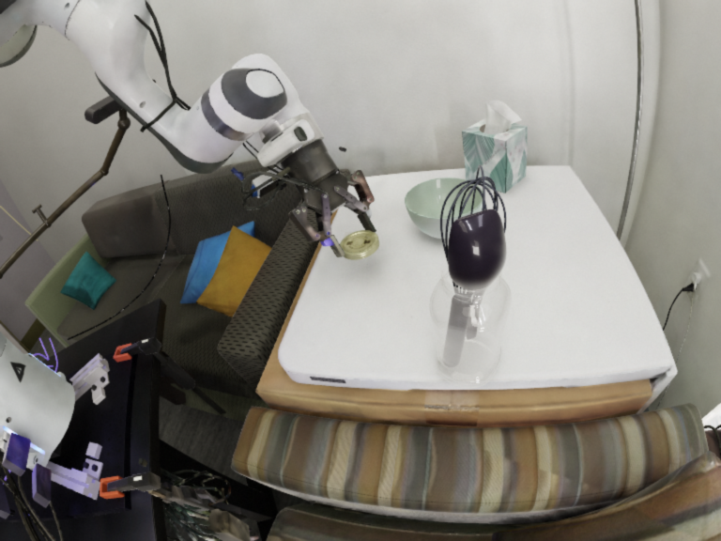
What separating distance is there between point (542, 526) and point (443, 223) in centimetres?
50.6

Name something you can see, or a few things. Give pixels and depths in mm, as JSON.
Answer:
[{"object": "gold jar lid", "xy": [360, 244], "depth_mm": 526}, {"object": "clear jar", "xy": [460, 339], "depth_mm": 312}, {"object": "tissue", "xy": [499, 120], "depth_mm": 616}, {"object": "black spoon", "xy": [473, 255], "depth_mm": 244}, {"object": "black whisk", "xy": [478, 179], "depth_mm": 243}, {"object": "teal cushion", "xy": [88, 291], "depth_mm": 1184}]

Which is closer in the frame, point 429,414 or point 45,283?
point 429,414

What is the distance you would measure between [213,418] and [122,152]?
4.237 feet

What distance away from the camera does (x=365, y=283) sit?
571 mm

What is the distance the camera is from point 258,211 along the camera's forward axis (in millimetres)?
1030

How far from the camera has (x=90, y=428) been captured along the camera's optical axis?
0.355 m

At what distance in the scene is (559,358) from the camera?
14.77 inches

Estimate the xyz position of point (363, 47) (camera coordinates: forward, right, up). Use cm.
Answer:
(80.4, 1.0, 64.5)

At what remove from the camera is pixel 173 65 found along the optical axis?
0.903 meters

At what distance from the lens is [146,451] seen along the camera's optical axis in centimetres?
33.4

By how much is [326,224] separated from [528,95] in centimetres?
76.3

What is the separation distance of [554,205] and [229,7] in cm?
108.4

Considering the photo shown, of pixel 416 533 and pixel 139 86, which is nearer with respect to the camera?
pixel 139 86

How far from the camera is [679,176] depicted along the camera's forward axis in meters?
0.615

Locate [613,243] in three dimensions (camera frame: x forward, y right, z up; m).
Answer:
(0.492, 0.475, 0.050)

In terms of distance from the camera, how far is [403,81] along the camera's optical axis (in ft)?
2.811

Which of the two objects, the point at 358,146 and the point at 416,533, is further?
the point at 358,146
